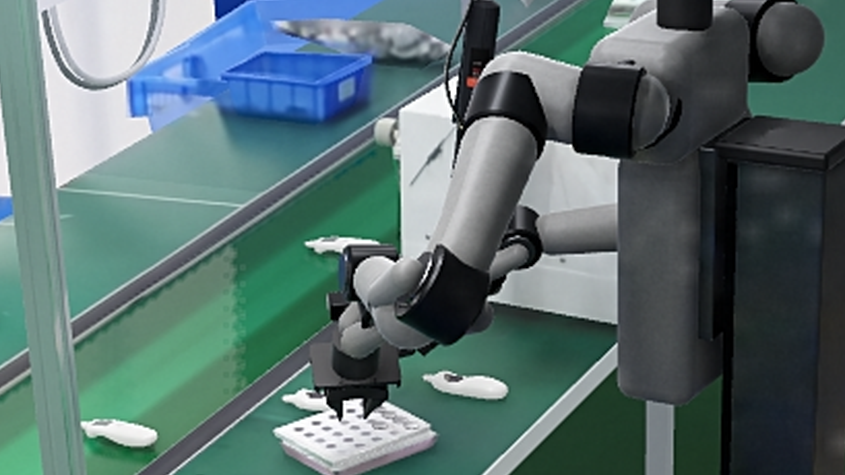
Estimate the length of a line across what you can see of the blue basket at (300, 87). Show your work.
Physical span ≈ 23.1 cm
Opposite edges: (227, 85), (359, 90)
Apparent span = √((359 − 227)² + (90 − 85)²) = 132 px
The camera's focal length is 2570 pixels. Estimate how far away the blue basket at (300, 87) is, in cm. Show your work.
Distance = focal length × physical span / apparent span = 2570 × 23.1 / 132 = 449.8 cm
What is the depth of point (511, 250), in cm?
318.4
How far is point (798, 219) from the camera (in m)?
2.719
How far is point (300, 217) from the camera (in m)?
3.992
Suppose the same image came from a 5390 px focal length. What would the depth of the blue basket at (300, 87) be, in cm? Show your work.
Distance = focal length × physical span / apparent span = 5390 × 23.1 / 132 = 943.3 cm
